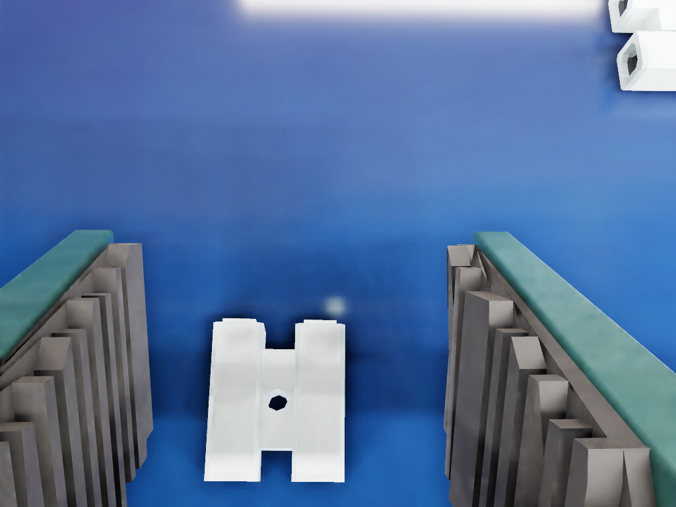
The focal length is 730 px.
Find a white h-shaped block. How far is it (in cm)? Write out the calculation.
Pixel: (300, 382)
Edges: (209, 399), (344, 400)
Size in pixels = √((344 − 209)² + (400 − 399)²) = 135 px
Actual size ≈ 1.7 cm
Distance = focal length × actual size ÷ size in pixels = 730 × 1.7 ÷ 135 = 9.2 cm
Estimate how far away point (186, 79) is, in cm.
11.5
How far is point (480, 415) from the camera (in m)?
0.06
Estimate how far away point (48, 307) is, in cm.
5.9
